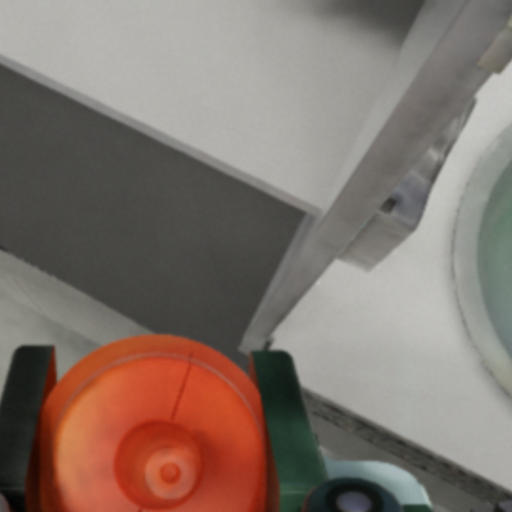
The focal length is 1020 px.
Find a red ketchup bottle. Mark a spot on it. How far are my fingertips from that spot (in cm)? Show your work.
Where the fingertips would meet: at (154, 401), depth ≈ 16.5 cm
Red ketchup bottle: at (186, 480), depth ≈ 11.8 cm
Forward = object depth − fingertip depth = 11.8 − 16.5 = -4.7 cm
Right of the fingertips ≈ 0.4 cm
Down from the fingertips ≈ 0.3 cm
Straight-line distance = √(forward² + right² + down²) = √((-4.7)² + 0.4² + 0.3²) = 4.7 cm
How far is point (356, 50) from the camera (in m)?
0.278
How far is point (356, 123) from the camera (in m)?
0.275
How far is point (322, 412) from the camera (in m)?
0.474
